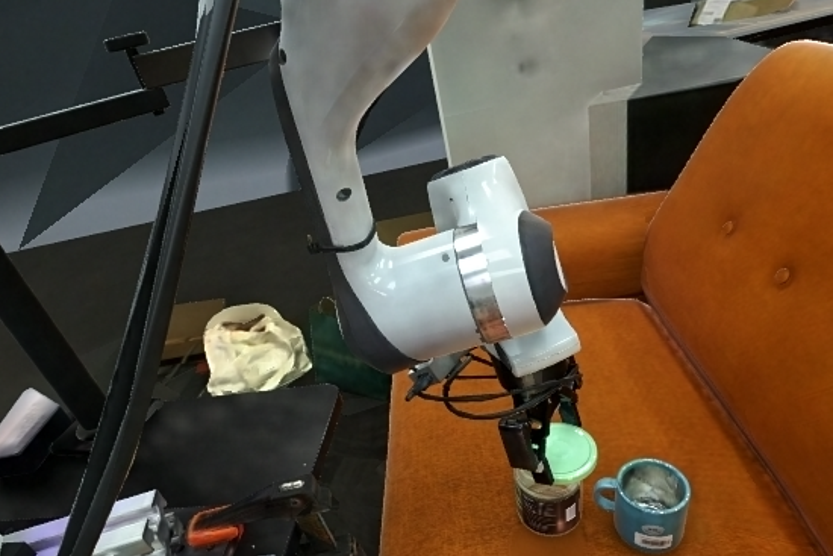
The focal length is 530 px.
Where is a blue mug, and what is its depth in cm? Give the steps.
Position in the image: (652, 490)
Edges: (616, 528), (685, 478)
Size in pixels = √((685 - 616)² + (528 - 478)²) = 85 px
Real size ≈ 10.7 cm
Depth = focal length × real size / size in pixels = 530 × 10.7 / 85 = 66.7 cm
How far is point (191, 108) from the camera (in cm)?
11.6
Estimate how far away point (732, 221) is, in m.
0.876
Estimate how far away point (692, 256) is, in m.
0.946
